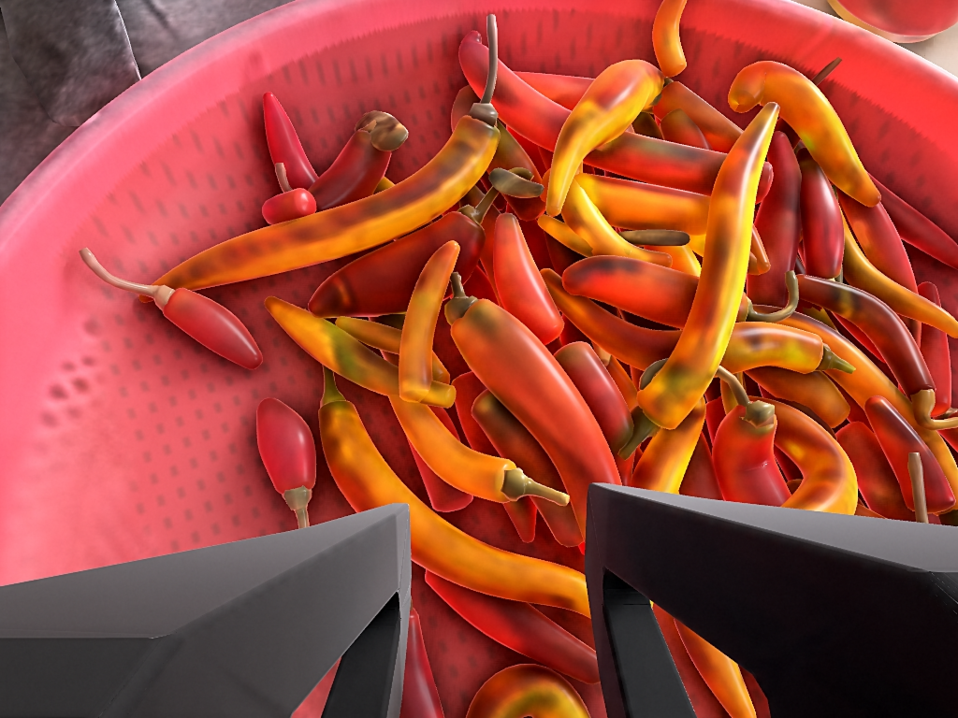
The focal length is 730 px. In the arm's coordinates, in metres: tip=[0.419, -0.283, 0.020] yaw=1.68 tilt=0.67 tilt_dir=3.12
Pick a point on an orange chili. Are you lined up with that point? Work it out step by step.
Orange chili: at (457, 564)
Where the gripper would land if lowered straight down: (455, 596)
Gap right in the picture: about 0.000 m
Gap up in the picture: about 0.007 m
Picture right, in the arm's axes = (cos(yaw), sin(yaw)) = (cos(1.68), sin(1.68)) = (-0.109, 0.994)
Picture up, in the arm's axes = (-sin(yaw), cos(yaw)) = (-0.994, -0.109)
Move = gap right * picture right + gap up * picture up = 0.000 * (-0.109, 0.994) + 0.007 * (-0.994, -0.109) = (-0.007, -0.001) m
New position = tip + move = (0.419, -0.283) + (-0.007, -0.001) = (0.412, -0.284) m
Distance to move = sqrt((-0.007)^2 + (-0.001)^2) = 0.007 m
Lined up (within 0.02 m)? 0.007 < 0.02, so yes
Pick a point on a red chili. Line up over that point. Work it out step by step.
Red chili: at (276, 423)
Where the gripper would land if lowered straight down: (455, 596)
Gap right in the picture: about -0.050 m
Gap up in the picture: about 0.045 m
Picture right, in the arm's axes = (cos(yaw), sin(yaw)) = (cos(1.68), sin(1.68)) = (-0.109, 0.994)
Picture up, in the arm's axes = (-sin(yaw), cos(yaw)) = (-0.994, -0.109)
Move = gap right * picture right + gap up * picture up = -0.050 * (-0.109, 0.994) + 0.045 * (-0.994, -0.109) = (-0.039, -0.055) m
New position = tip + move = (0.419, -0.283) + (-0.039, -0.055) = (0.380, -0.338) m
Distance to move = sqrt((-0.039)^2 + (-0.055)^2) = 0.067 m
Lined up before the move (within 0.02 m)? 0.067 >= 0.02, so no
